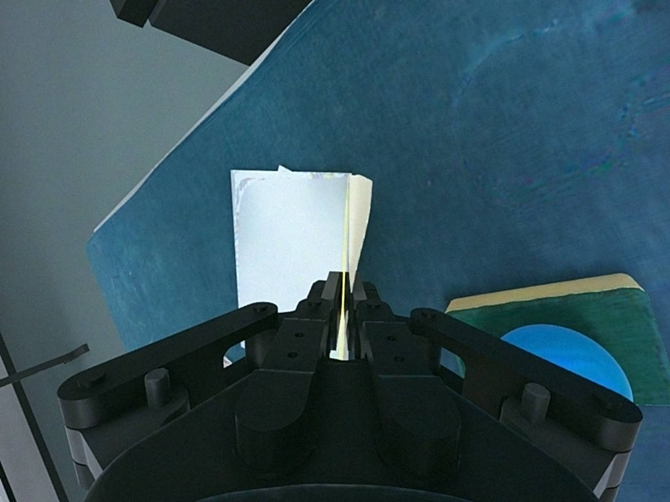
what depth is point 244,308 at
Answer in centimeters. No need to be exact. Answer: 11 cm
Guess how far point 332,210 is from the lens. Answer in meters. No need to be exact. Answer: 0.27 m
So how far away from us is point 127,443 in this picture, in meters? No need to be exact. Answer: 0.06 m
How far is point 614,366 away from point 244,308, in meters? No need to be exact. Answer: 0.17 m
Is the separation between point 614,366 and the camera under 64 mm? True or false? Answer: false
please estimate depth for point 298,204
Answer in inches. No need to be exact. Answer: 11 in
